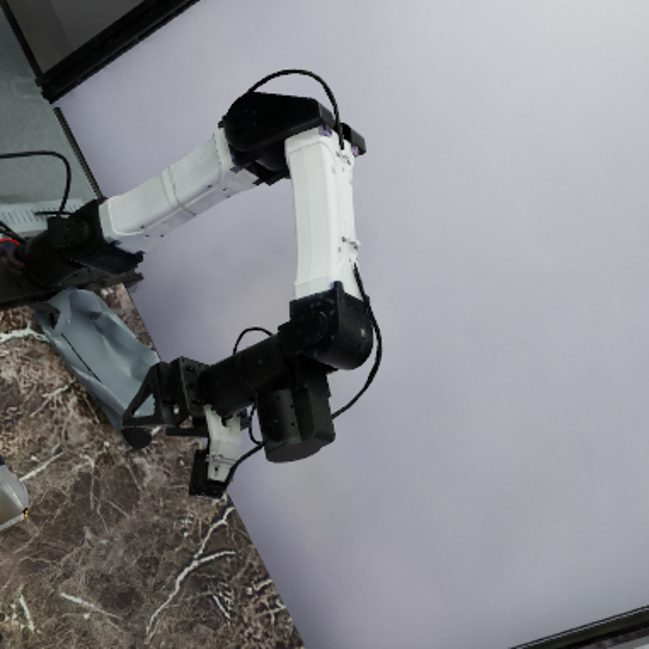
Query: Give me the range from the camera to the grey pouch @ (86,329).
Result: 1.32 m.
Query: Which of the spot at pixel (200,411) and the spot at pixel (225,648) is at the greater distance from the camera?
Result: The spot at pixel (225,648).
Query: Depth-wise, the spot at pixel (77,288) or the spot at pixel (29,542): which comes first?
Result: The spot at pixel (29,542).
